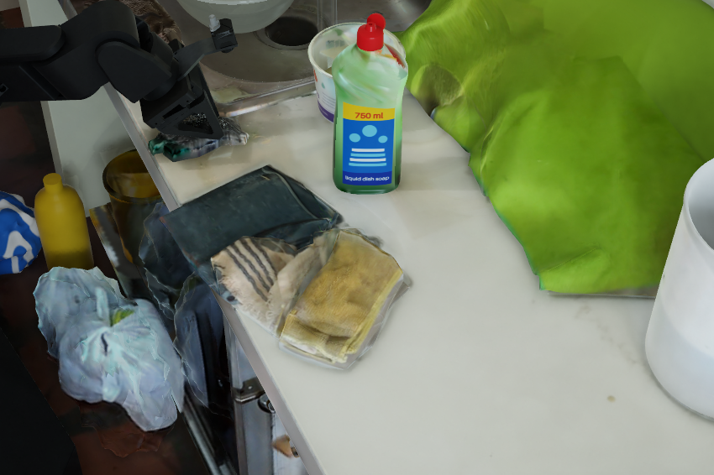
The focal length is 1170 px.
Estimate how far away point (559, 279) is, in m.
1.229
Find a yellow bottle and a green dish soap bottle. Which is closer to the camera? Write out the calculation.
Yellow bottle: pixel (60, 213), depth: about 238.2 cm
Green dish soap bottle: pixel (359, 127), depth: about 128.1 cm
Comparison: 128.1 < 238.2
Closer: green dish soap bottle
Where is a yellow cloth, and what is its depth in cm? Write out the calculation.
Position in the image: (345, 331)
Endpoints: (308, 284), (378, 327)
Size in pixels = sqrt((378 - 308)^2 + (327 - 284)^2) = 82 px
Real size: about 8.3 cm
Distance = focal length * real size / size in pixels = 1170 * 8.3 / 82 = 118.4 cm
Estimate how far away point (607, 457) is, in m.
1.100
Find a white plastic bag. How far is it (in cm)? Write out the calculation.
Position in the image: (112, 348)
Endpoints: (58, 379), (158, 335)
Size in pixels = sqrt((158 - 58)^2 + (379 - 335)^2) = 109 px
Real size: about 20.5 cm
Distance = focal length * real size / size in pixels = 1170 * 20.5 / 109 = 220.0 cm
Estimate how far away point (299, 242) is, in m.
1.265
